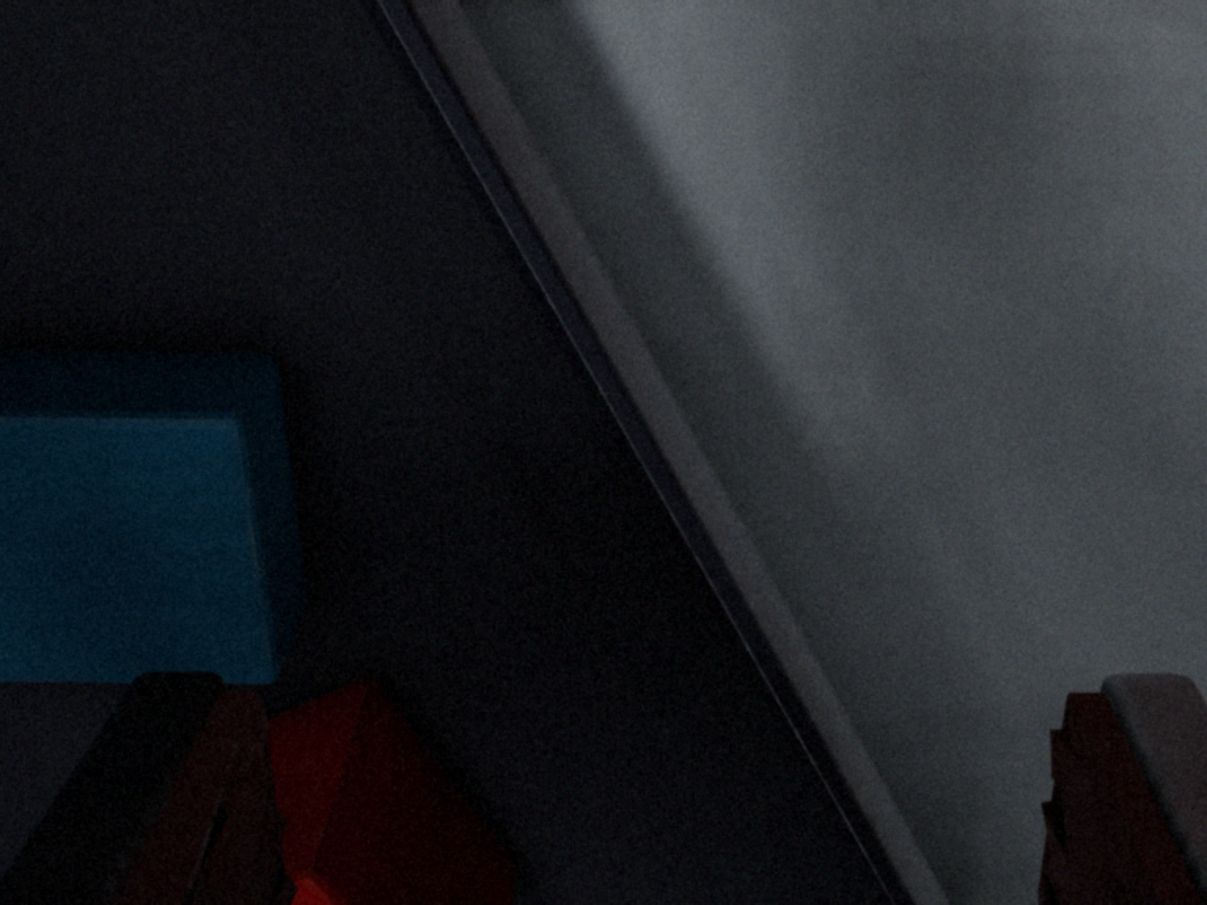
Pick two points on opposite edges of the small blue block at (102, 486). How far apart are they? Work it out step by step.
Actual span ≈ 3.0 cm
Opposite edges: (102, 350), (102, 683)
Span in the image = 683 - 350 = 333 px
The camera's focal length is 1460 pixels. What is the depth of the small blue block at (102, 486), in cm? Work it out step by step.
Depth = focal length * actual span / span in the image = 1460 * 3.0 / 333 = 13.2 cm
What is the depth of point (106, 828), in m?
0.073
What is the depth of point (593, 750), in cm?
15.6
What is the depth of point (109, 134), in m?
0.124
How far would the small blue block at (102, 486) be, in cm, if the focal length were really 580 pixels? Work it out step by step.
Depth = focal length * actual span / span in the image = 580 * 3.0 / 333 = 5.2 cm
